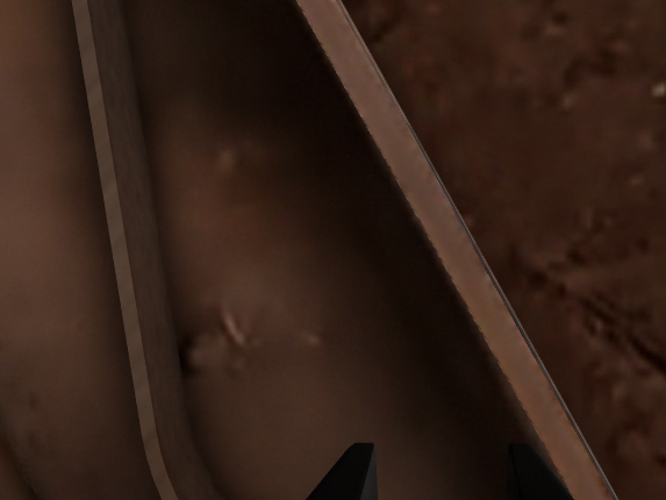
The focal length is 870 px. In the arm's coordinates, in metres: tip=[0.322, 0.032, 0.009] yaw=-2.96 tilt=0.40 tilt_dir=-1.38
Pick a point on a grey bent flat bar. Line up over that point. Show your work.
Grey bent flat bar: at (140, 309)
Where the gripper would land: (447, 359)
Gap right in the picture ≈ -0.061 m
Gap up in the picture ≈ 0.014 m
Picture right, in the arm's axes = (cos(yaw), sin(yaw)) = (cos(-2.96), sin(-2.96)) = (-0.984, -0.181)
Picture up, in the arm's axes = (-sin(yaw), cos(yaw)) = (0.181, -0.984)
Move = gap right * picture right + gap up * picture up = -0.061 * (-0.984, -0.181) + 0.014 * (0.181, -0.984) = (0.063, -0.003) m
New position = tip + move = (0.322, 0.032) + (0.063, -0.003) = (0.385, 0.029) m
Length of the move = sqrt(0.063^2 + (-0.003)^2) = 0.063 m
Lined up to begin with (within 0.02 m)? 0.063 >= 0.02, so no
